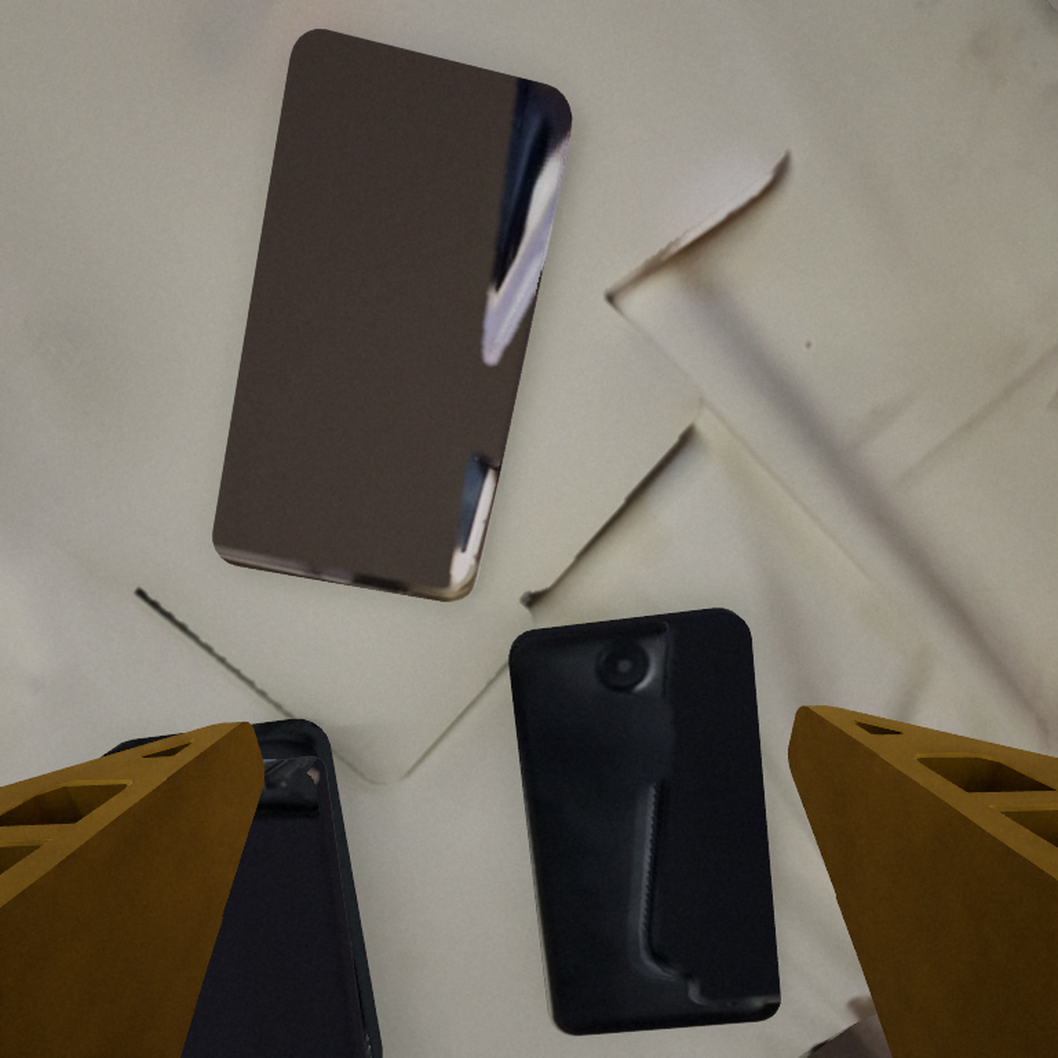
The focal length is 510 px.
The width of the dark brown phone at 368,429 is 71 millimetres.
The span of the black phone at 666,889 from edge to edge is 70 millimetres.
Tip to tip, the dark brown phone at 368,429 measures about 132 millimetres.
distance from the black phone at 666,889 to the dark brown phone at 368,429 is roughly 159 millimetres
